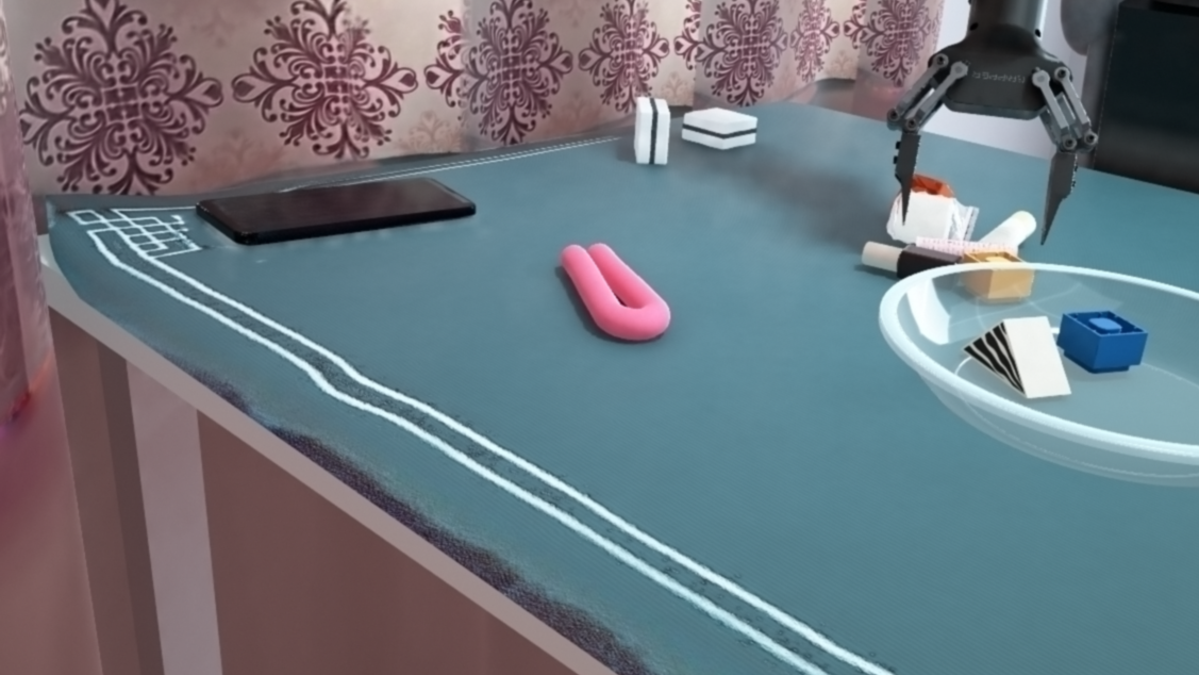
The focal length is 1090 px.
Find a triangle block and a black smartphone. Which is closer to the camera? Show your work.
Triangle block: pixel (1034, 360), depth: about 56.0 cm
Black smartphone: pixel (316, 211), depth: about 71.7 cm
Comparison: 56.0 < 71.7
Answer: triangle block
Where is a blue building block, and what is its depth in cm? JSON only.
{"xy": [1100, 345], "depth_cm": 57.6}
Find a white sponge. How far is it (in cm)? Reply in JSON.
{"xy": [647, 147], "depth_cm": 92.7}
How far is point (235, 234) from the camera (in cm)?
66.9
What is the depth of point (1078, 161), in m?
1.125
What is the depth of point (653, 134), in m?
0.923
